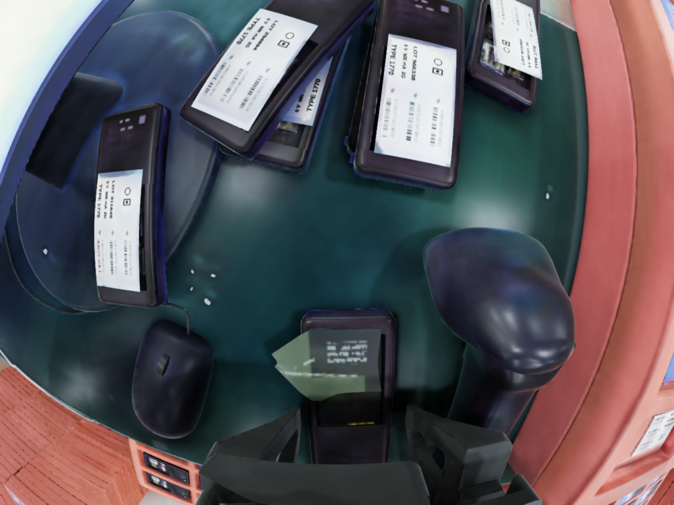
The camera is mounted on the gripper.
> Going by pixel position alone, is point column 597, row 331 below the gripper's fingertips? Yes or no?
no
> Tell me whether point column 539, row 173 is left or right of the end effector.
right
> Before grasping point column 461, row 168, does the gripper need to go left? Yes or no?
no
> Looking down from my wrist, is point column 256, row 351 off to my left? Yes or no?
yes
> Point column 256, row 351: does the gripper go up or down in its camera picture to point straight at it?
up
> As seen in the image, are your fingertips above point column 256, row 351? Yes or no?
no
